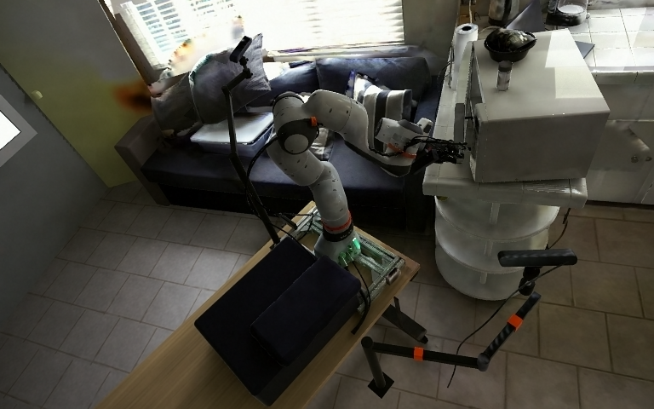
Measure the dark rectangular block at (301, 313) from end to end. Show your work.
True size ≈ 37.4 cm
Edges: (265, 350), (345, 270)
Size in the image = √((345 - 265)² + (350 - 270)²) = 113 px
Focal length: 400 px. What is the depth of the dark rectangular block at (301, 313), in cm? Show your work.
Depth = focal length · true size / size in the image = 400 · 37.4 / 113 = 132.4 cm
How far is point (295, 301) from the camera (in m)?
1.36
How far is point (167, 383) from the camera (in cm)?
149.2
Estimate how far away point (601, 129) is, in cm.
126.0
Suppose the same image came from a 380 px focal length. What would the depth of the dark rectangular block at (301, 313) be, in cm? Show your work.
Depth = focal length · true size / size in the image = 380 · 37.4 / 113 = 125.8 cm
